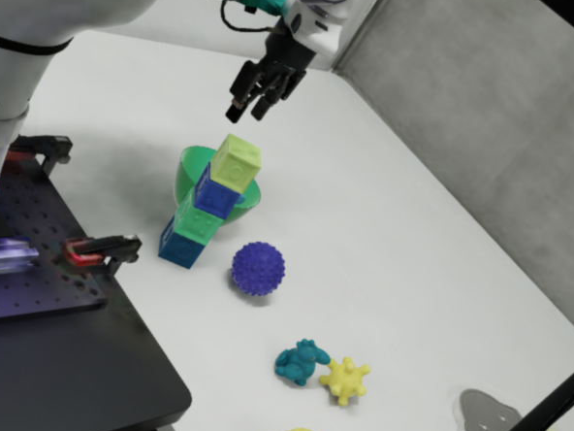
Query: The surface at column 354, row 325: less than 7 feet from camera? Yes or no?
Result: Yes.
Query: Give the 3D distance separating the lime green block at column 228, row 160 and the teal toy at column 287, row 365. Use feet. Roughly is fine. Say it as you would aloud.
Result: One foot.
Query: Which is the far one, the surface at column 60, row 21 or the purple ball at column 263, row 278?
Result: The purple ball at column 263, row 278.
